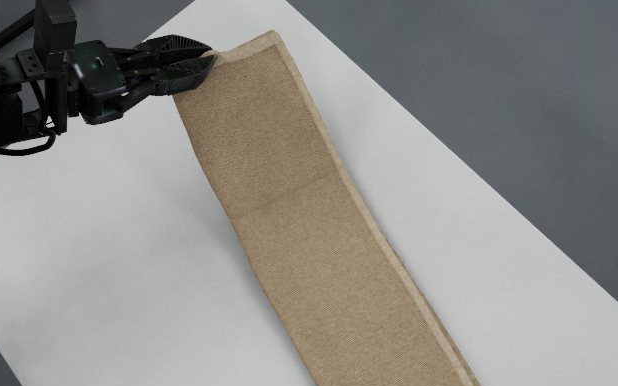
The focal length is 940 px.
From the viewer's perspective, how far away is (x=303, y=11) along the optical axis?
2330 mm

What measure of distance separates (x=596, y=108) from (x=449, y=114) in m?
0.319

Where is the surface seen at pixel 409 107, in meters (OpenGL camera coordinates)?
(0.230, 0.196, -2.156)

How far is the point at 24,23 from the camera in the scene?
96.15 inches

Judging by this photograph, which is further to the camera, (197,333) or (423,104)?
(423,104)

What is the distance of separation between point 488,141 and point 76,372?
1.192m

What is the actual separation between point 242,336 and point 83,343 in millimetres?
206

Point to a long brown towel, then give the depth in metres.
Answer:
(316, 245), 1.157 metres

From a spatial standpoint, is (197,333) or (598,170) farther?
(598,170)

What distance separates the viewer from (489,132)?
6.857 feet

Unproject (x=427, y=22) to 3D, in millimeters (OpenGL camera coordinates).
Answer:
(283, 407, -2248)

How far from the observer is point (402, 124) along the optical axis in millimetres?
1226

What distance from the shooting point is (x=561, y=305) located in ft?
3.562

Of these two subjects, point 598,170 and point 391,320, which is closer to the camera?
point 391,320

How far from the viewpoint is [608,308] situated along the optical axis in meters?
1.074

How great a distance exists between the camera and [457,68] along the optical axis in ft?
7.142

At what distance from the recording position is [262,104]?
1.175 meters

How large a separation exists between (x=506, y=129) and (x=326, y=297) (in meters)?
1.076
